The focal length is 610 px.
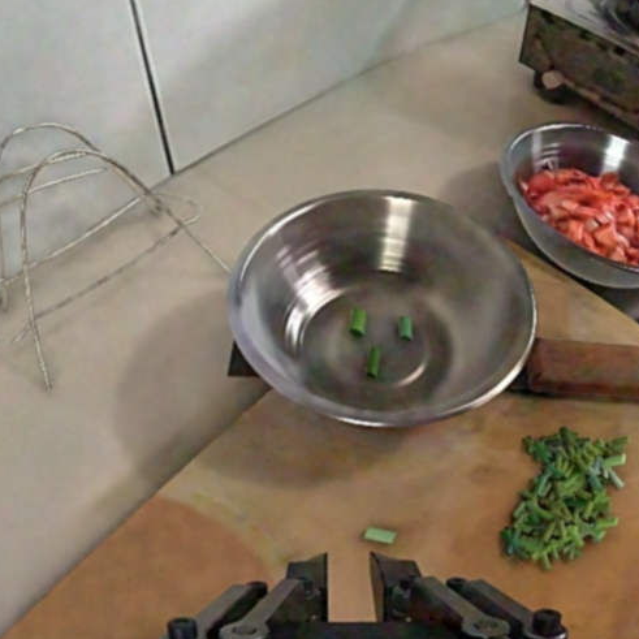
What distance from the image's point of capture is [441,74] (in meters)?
0.643

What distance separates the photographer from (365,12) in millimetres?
583

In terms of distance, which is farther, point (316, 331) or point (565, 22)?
point (565, 22)

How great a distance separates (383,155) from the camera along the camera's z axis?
0.542 metres

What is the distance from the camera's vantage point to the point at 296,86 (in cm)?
58.2

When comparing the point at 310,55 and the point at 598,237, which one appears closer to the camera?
the point at 598,237

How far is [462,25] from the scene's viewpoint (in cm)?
71.5

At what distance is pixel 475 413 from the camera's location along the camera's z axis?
13.30 inches

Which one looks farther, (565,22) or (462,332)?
(565,22)

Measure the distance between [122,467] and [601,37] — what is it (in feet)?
1.875

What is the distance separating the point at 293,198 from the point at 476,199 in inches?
6.06

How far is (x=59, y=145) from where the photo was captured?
1.401 ft

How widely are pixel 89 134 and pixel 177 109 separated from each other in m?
0.084

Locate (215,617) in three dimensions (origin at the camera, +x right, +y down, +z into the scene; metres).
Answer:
(-0.023, 0.065, 0.122)

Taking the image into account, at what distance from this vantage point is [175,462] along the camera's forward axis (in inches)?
13.99

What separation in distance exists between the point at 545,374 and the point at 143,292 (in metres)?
0.288

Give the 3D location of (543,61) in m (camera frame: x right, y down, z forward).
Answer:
(0.237, -0.285, 0.593)
